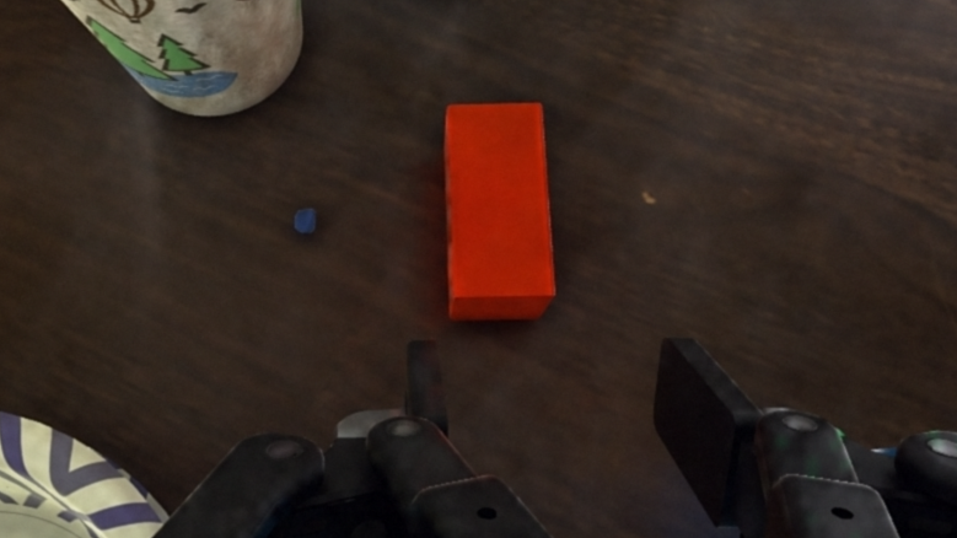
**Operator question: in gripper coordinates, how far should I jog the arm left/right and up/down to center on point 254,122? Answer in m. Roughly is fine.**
0.08 meters to the left / 0.04 meters up

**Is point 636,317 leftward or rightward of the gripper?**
right

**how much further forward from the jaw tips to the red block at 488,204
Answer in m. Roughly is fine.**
0.06 meters

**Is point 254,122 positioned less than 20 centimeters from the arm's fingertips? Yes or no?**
yes

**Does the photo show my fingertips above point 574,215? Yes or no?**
no

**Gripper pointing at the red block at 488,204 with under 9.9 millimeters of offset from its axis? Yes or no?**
no

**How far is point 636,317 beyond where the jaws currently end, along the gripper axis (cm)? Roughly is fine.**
7 centimeters

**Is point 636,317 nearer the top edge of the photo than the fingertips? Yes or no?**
yes

